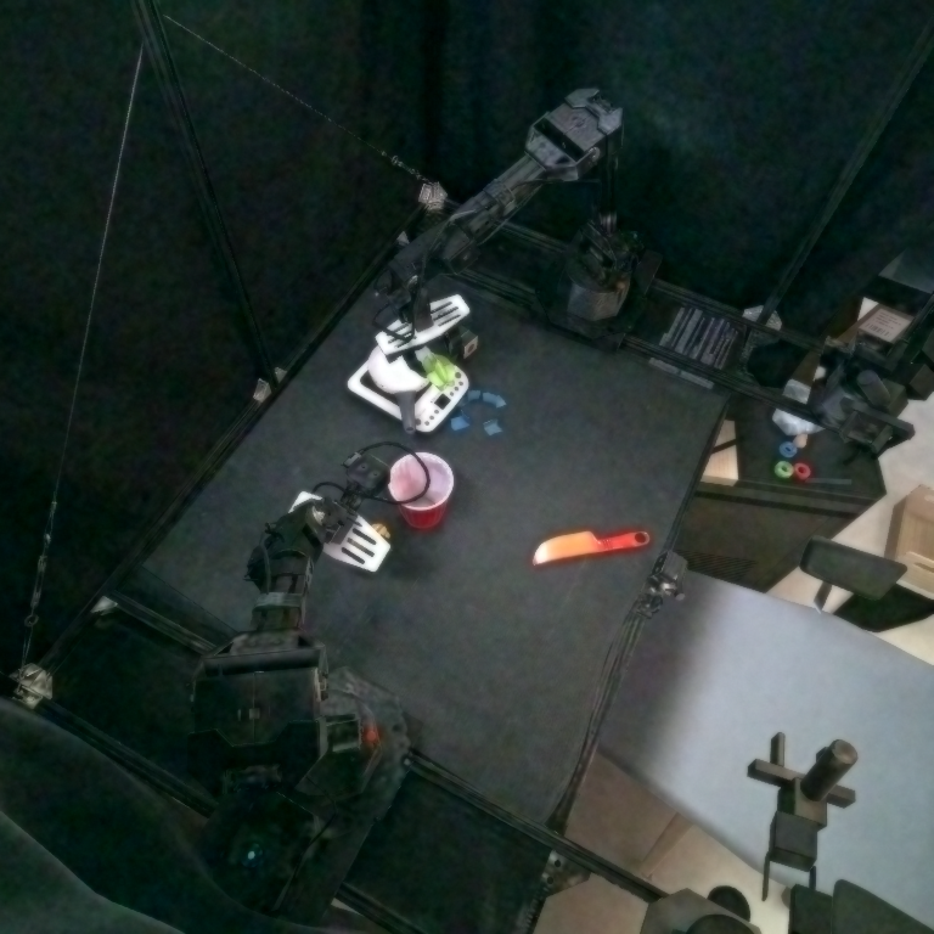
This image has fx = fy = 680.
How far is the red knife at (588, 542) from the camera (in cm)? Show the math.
Real span: about 19.0 cm
Opposite edges: (535, 553), (646, 532)
Apparent span = sqrt((646 - 535)^2 + (553 - 532)^2) = 113 px
Depth = focal length * real span / apparent span = 680 * 19.0 / 113 = 114.3 cm
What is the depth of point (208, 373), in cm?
106.0
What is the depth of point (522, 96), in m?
1.237
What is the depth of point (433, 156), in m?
1.413
